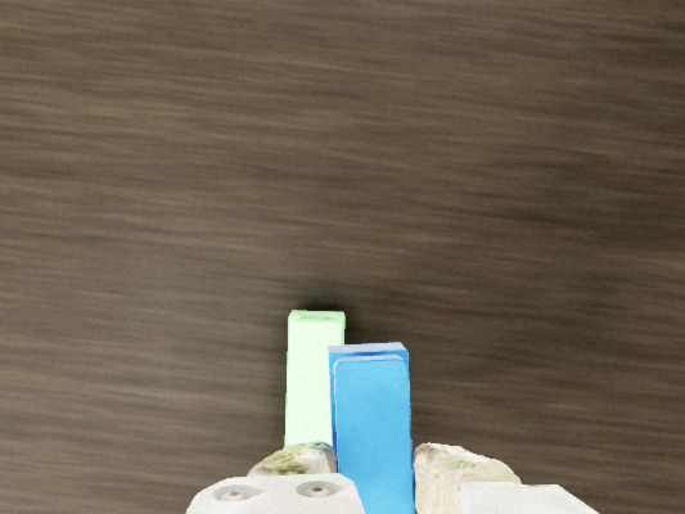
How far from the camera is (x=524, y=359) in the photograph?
0.712 feet

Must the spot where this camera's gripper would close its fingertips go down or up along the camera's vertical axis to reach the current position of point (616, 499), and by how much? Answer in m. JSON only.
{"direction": "down", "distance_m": 0.034}

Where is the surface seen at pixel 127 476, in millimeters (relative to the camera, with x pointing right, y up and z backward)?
(-77, -79, -217)

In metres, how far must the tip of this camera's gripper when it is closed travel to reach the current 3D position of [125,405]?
0.103

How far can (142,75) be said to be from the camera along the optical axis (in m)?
0.213

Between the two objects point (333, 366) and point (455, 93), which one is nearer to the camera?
point (333, 366)

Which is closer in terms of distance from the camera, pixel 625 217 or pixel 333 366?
pixel 333 366

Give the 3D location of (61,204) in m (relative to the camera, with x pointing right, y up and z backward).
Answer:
(-0.100, 0.019, -0.214)

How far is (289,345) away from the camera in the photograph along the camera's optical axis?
0.640ft

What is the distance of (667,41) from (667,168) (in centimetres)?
4.4

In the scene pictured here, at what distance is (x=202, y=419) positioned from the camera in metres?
0.216

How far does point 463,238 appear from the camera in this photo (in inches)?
8.49

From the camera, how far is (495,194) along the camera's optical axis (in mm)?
215

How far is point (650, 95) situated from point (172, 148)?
6.67 inches

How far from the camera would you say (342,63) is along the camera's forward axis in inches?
8.41

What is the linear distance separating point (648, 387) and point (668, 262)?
0.147 ft

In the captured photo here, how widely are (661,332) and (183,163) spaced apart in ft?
0.590

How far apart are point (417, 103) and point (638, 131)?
7.8 cm

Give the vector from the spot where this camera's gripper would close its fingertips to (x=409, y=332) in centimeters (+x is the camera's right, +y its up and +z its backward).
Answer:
(2.3, 2.5, -6.6)

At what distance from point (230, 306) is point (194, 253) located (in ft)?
0.075

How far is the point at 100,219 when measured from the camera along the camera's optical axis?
8.44 inches

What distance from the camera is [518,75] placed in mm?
214

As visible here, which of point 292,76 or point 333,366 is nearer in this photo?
point 333,366

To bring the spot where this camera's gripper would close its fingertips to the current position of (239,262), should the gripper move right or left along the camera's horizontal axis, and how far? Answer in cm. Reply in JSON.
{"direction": "left", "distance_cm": 3.7}

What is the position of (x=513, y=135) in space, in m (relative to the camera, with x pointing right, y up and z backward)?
(0.060, 0.043, -0.215)
